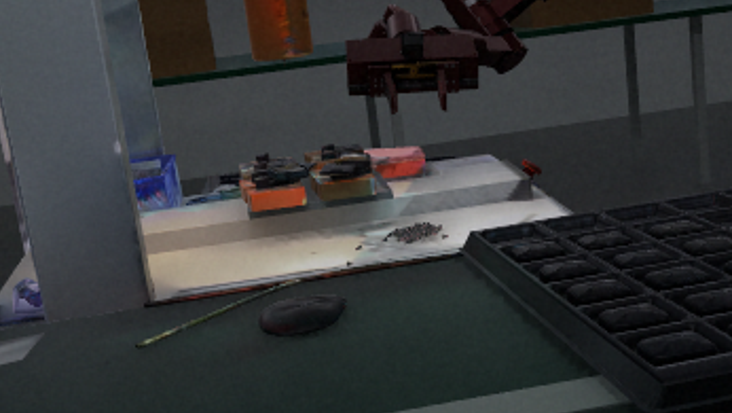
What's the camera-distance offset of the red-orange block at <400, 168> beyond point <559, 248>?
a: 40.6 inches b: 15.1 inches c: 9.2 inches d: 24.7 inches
b: 15.1 inches
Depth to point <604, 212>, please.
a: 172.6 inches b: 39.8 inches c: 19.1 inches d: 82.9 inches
b: 39.8 inches
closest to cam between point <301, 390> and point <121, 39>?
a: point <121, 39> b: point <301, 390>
b: point <301, 390>
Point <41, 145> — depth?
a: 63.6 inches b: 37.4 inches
b: 37.4 inches
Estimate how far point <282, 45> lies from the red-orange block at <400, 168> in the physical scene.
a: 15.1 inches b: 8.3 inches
b: 8.3 inches
